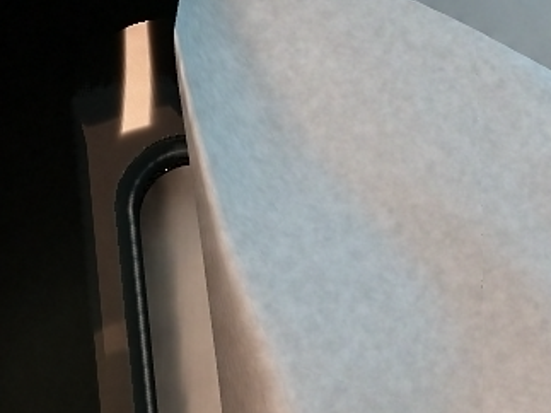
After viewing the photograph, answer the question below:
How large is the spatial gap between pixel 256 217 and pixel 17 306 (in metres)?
0.07

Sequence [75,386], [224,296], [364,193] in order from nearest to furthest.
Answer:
1. [224,296]
2. [364,193]
3. [75,386]

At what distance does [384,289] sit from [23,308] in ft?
0.27

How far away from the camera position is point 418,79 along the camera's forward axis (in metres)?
0.20

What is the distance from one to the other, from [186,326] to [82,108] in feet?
0.19

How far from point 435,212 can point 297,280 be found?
31mm

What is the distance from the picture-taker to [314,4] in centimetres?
20.4

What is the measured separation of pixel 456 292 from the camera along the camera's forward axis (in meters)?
0.19

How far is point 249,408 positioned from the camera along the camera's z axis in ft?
0.57

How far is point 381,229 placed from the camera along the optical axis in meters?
0.19

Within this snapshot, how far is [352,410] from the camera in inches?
6.79

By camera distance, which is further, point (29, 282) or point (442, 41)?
point (29, 282)

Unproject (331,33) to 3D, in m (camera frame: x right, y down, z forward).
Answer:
(0.010, -0.031, 0.203)

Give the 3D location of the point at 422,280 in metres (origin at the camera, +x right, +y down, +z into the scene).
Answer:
(0.025, 0.013, 0.191)

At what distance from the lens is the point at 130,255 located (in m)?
0.23

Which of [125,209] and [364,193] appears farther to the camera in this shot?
[125,209]

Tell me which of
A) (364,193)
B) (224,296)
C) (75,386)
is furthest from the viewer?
(75,386)

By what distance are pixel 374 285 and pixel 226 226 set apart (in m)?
0.03

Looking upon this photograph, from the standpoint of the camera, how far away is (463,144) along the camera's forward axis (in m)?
0.20

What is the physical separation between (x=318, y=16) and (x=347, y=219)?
0.128 feet

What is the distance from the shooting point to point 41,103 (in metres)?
0.24

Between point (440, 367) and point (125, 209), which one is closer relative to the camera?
point (440, 367)

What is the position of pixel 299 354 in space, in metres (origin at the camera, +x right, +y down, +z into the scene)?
(0.004, 0.023, 0.170)
